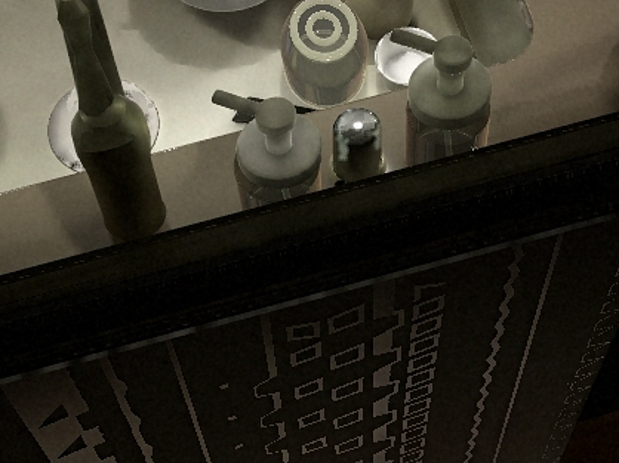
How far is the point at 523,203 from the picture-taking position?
3.823 ft

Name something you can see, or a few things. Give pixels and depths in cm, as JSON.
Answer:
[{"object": "clear glass container", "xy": [339, 61], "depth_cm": 142.0}, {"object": "soap bottle", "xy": [431, 126], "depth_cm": 111.6}]

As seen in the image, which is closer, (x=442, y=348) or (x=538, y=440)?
(x=442, y=348)

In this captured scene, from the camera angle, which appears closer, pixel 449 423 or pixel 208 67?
pixel 208 67

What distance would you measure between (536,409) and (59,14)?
0.86 m

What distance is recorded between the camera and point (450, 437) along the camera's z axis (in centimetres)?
169.7

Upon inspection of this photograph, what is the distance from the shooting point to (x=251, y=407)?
4.633ft

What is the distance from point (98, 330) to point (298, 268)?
160 millimetres

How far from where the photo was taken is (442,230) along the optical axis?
46.05 inches

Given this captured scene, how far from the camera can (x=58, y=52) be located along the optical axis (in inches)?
60.10

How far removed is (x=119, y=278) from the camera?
106.7 centimetres

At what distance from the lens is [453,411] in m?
1.61

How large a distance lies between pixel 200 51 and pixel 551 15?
0.40 metres

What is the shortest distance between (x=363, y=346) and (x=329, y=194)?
0.30 meters

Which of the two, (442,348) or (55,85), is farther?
(55,85)

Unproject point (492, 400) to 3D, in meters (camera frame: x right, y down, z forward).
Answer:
(0.193, 0.178, 1.611)

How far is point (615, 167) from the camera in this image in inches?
45.18

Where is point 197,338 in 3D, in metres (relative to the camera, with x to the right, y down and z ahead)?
(-0.090, 0.085, 1.219)
